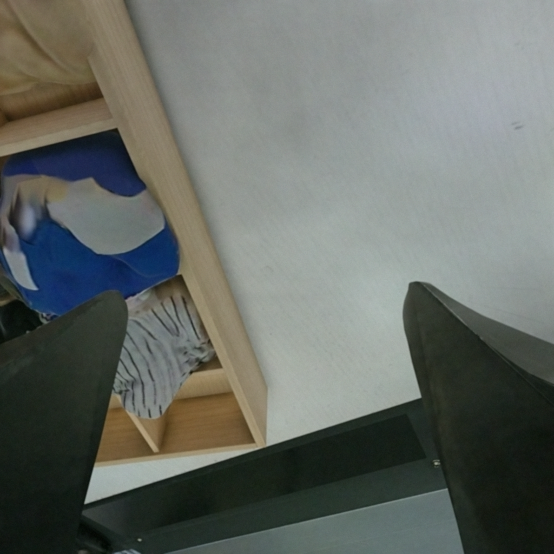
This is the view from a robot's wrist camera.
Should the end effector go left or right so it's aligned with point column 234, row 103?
Left for point column 234, row 103.
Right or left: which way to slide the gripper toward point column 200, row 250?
Should be left.
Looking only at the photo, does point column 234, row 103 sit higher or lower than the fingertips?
Point column 234, row 103 is higher in the photo.
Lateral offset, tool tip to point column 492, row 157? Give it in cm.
Around 11.9 centimeters right.
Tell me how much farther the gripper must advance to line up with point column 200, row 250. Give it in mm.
Point column 200, row 250: 75 millimeters.
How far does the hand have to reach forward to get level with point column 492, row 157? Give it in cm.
10.8 centimeters forward.
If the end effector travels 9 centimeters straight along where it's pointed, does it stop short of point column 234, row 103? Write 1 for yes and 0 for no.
1
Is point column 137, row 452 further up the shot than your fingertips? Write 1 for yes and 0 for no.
0.
